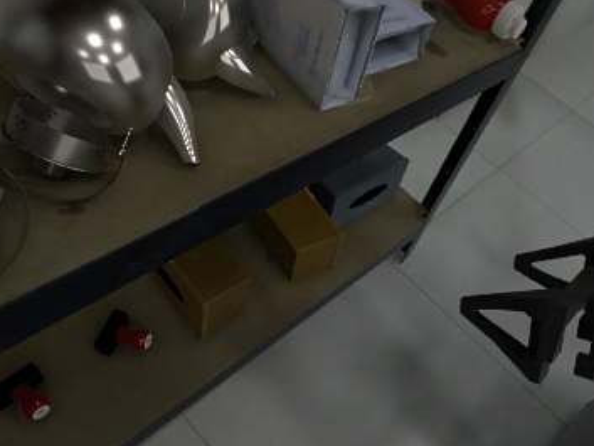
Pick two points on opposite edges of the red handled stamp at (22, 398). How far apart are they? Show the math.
Real size ≈ 7.2 cm
Edge pixels: (8, 377), (36, 419)
Apparent size = √((36 − 8)² + (419 − 377)²) = 50 px
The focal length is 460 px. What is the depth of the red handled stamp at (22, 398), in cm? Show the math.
Depth = focal length × real size ÷ apparent size = 460 × 7.2 ÷ 50 = 66.2 cm
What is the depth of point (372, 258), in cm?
94.3
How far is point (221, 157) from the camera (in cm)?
43.0
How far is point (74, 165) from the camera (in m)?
0.345
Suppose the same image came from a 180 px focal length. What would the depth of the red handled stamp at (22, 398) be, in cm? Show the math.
Depth = focal length × real size ÷ apparent size = 180 × 7.2 ÷ 50 = 25.9 cm
